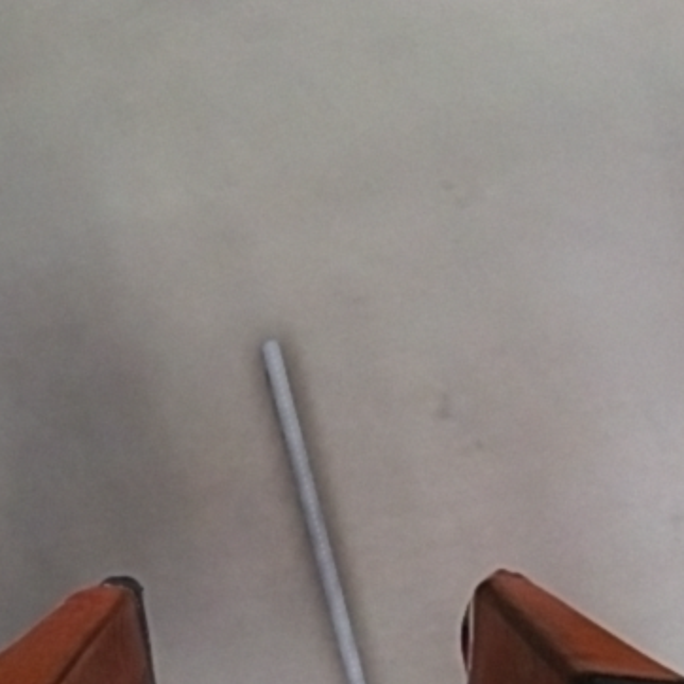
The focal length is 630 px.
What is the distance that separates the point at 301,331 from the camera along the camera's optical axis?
0.194 m

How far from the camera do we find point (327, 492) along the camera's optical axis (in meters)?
0.190

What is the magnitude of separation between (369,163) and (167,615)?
164 mm

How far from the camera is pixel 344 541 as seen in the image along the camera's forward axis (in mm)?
188

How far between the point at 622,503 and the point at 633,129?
120 mm

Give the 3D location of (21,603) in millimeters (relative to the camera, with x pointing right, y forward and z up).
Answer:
(-121, 201, -96)

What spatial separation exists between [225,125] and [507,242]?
0.099 meters

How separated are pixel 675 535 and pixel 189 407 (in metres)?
0.162

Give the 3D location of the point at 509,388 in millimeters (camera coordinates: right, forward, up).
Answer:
(50, 185, -13)

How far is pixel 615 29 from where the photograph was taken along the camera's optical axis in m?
0.188

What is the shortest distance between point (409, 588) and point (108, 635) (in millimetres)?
136

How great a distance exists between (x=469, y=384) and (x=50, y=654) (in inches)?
5.90

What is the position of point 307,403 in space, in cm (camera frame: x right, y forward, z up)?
(-1.1, 19.2, -1.9)

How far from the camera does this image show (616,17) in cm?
18.8

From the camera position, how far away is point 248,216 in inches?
7.83

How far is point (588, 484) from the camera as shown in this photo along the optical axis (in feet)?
0.590

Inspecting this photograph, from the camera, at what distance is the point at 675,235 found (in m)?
0.182

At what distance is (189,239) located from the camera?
20.1 centimetres
